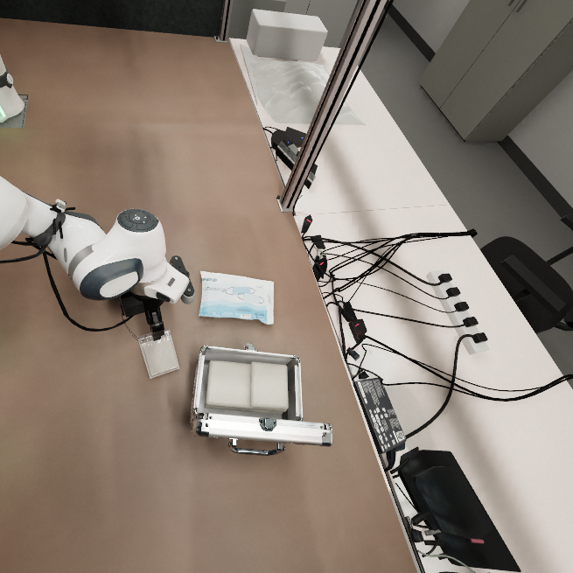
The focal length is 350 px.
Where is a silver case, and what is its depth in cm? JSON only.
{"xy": [267, 424], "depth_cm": 61.0}
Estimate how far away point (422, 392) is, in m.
1.026
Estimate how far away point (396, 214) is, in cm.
141.5
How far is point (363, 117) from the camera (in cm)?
175.2
